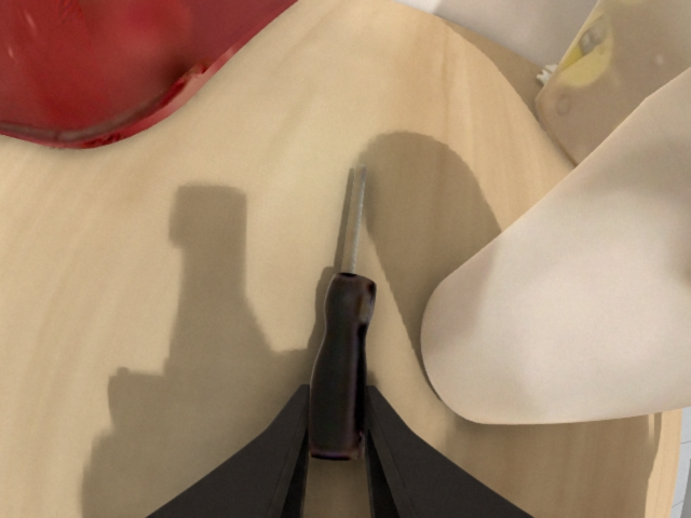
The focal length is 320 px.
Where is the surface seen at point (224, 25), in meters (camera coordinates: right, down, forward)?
(-0.084, -0.161, 0.170)

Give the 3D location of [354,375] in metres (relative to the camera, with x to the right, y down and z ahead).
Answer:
(0.003, 0.037, 0.099)

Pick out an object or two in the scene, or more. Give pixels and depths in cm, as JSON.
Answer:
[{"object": "black handled screwdriver", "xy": [340, 376], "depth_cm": 9.7}]

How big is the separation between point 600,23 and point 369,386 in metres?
0.291

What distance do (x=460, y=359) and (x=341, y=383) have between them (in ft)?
0.128

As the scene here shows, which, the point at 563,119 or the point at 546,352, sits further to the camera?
the point at 563,119

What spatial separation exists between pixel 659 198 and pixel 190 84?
0.211 m

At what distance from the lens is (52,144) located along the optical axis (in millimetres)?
122

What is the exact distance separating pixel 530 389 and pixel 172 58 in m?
0.220

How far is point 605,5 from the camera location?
13.1cm

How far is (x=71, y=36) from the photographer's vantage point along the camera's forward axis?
8.7 cm

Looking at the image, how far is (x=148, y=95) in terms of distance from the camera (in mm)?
140

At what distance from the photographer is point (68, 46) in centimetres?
9.0

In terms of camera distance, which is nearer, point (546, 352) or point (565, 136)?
point (546, 352)

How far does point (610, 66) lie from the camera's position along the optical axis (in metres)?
0.145

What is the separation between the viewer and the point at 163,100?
14.6cm

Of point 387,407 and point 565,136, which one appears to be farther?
point 565,136

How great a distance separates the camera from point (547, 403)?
2.63 inches
